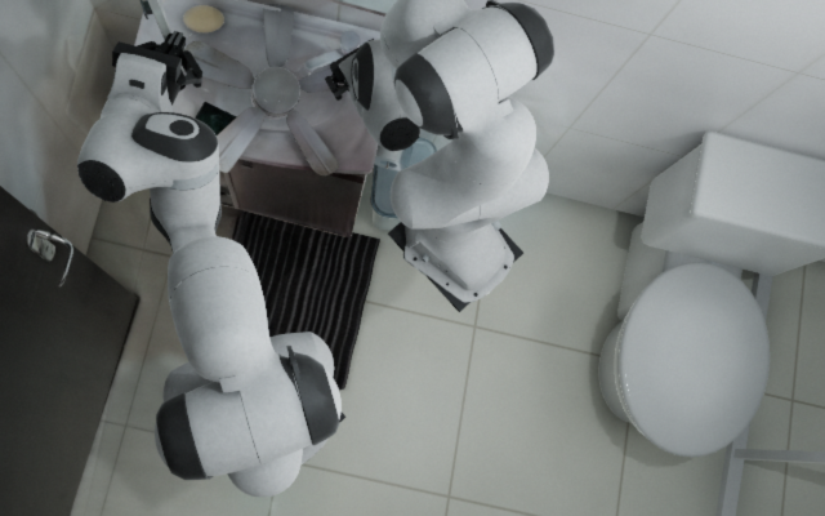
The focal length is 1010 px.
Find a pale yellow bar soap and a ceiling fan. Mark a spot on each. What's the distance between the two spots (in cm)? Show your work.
Pale yellow bar soap: pixel (200, 16), depth: about 199.7 cm
Ceiling fan: pixel (271, 94), depth: about 192.8 cm
Difference across the image: about 22.4 cm
Depth difference = 199.7 - 192.8 = 6.9 cm
Distance = sqrt(difference across the image^2 + depth difference^2) = sqrt(22.4^2 + 6.9^2) = 23.4 cm
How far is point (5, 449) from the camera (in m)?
1.866
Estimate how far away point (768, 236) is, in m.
2.176
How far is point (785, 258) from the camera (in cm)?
231.3
